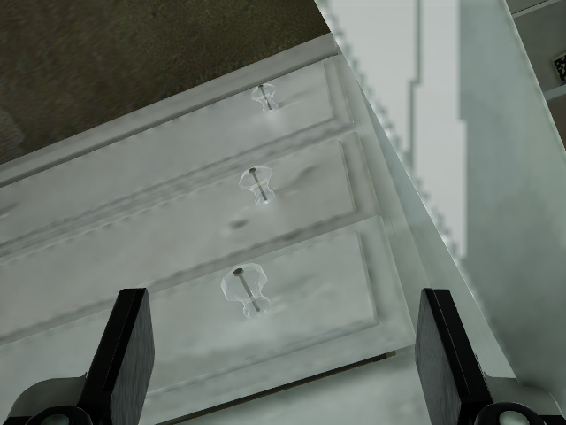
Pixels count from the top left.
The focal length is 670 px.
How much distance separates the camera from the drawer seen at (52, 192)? 929 millimetres
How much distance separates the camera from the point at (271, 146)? 766 millimetres
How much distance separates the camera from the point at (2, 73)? 1085 millimetres
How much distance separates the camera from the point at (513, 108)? 99 millimetres
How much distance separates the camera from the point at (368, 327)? 409 millimetres
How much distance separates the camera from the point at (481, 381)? 123 millimetres
